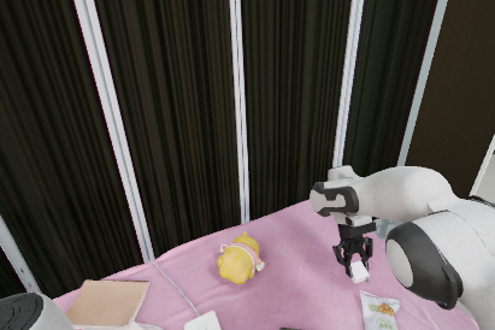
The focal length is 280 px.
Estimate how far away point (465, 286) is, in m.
0.36
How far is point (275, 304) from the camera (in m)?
0.87
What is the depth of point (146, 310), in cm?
85.4
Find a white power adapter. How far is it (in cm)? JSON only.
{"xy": [360, 273], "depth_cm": 86.6}
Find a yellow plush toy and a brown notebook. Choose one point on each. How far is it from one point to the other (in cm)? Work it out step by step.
Yellow plush toy: at (245, 259), depth ≈ 91.2 cm
Brown notebook: at (128, 300), depth ≈ 87.0 cm
Gap across the image ≈ 38.2 cm
Depth gap = 91.2 - 87.0 = 4.2 cm
Distance = sqrt(gap across the image^2 + depth gap^2) = sqrt(38.2^2 + 4.2^2) = 38.4 cm
